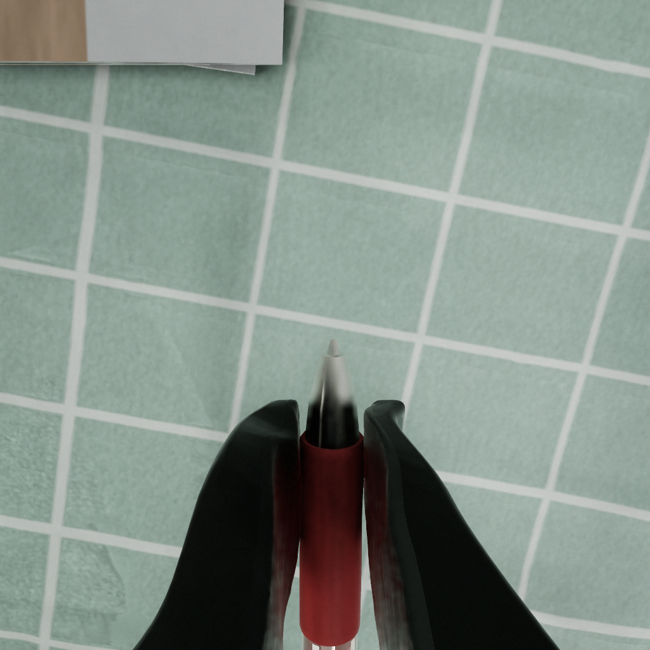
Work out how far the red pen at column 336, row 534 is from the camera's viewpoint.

94 millimetres.

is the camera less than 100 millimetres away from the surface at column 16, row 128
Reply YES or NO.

NO.

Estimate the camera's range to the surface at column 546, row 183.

149 millimetres.

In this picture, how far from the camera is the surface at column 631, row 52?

142 millimetres.

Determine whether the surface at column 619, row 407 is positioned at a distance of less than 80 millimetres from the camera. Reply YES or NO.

NO.

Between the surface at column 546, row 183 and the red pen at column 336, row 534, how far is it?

107 millimetres.

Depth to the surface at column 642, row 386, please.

160 millimetres.

